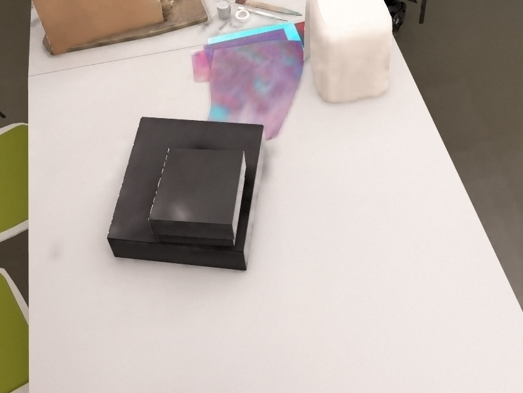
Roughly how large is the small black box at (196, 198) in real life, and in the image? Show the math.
Physical size: about 24.1 cm
Endpoints: (193, 243), (200, 149)
Size in the image = sqrt((200 - 193)^2 + (243 - 149)^2) = 94 px
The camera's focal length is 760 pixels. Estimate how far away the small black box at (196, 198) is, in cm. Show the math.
Depth = focal length * physical size / size in the image = 760 * 24.1 / 94 = 194.9 cm
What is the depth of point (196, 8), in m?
2.595
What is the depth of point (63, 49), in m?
2.556
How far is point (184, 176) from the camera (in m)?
1.911
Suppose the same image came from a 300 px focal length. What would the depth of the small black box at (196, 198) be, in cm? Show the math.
Depth = focal length * physical size / size in the image = 300 * 24.1 / 94 = 76.9 cm
